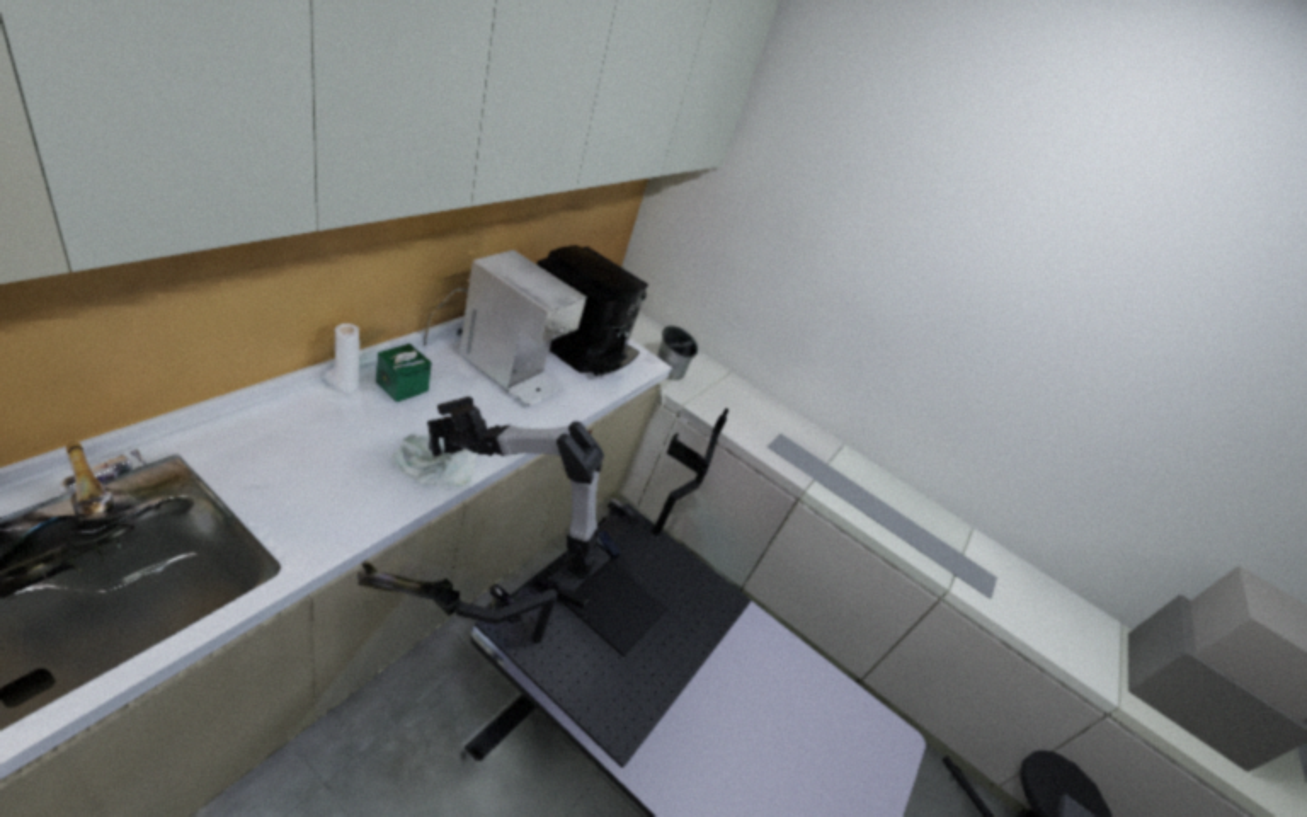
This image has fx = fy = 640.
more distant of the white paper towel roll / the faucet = white paper towel roll
